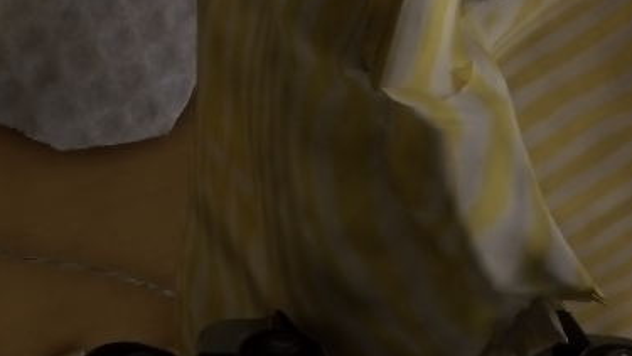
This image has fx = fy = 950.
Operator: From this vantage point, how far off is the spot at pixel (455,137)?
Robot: 108 mm.
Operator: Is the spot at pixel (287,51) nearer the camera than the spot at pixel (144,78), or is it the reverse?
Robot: The spot at pixel (287,51).
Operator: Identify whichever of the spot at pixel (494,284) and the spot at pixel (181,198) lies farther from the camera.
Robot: The spot at pixel (181,198).
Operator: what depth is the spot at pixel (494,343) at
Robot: 124 mm.
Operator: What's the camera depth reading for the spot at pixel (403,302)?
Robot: 118 mm.
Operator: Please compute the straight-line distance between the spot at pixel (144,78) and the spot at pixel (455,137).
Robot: 306 mm.
